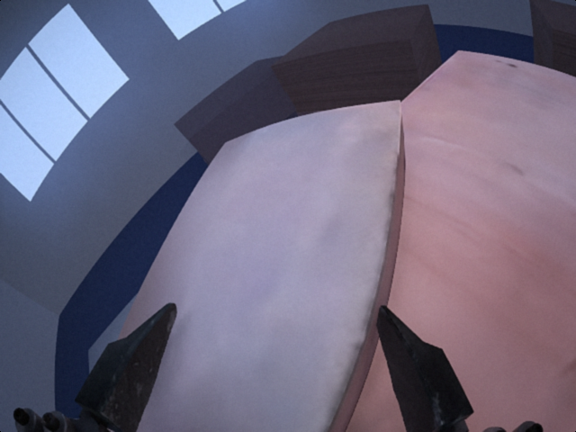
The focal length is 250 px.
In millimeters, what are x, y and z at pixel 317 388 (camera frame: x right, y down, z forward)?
(10, 58, 69)

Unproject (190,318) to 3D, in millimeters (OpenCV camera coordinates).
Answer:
(-53, 55, 119)

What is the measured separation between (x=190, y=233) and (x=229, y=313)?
8.5 cm

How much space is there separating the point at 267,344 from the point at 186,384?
0.051 metres

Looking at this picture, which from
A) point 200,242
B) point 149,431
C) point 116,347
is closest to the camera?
point 116,347

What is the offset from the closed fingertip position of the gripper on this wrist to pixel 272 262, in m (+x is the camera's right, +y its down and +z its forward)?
(-0.001, -0.017, 0.008)

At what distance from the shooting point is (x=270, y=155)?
170mm

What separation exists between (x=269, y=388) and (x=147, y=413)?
86 millimetres

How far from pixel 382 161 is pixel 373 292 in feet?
0.217

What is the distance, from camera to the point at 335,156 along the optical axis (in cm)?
13.5

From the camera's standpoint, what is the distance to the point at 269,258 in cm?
11.4

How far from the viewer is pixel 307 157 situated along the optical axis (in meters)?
0.146

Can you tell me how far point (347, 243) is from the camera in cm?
9.8

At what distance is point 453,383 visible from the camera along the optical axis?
49mm

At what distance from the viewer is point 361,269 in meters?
0.088

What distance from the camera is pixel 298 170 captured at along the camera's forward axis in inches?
5.63

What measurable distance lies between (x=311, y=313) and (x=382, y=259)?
33 millimetres

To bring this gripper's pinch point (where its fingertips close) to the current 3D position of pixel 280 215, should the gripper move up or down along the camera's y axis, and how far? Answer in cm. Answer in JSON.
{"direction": "up", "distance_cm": 3.8}

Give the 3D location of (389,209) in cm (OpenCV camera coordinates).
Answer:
(4.2, -0.3, 9.7)

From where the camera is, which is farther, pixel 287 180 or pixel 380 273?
pixel 287 180

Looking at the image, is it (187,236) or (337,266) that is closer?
(337,266)

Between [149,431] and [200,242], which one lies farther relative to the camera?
[200,242]

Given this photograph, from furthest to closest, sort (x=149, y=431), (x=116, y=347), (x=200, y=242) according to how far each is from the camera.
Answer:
(x=200, y=242), (x=149, y=431), (x=116, y=347)

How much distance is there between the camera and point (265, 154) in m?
0.175

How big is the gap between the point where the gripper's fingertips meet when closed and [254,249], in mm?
31

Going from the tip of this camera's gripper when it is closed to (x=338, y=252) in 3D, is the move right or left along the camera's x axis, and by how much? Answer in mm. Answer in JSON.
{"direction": "right", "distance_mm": 26}

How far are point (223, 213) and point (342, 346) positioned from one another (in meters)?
0.114
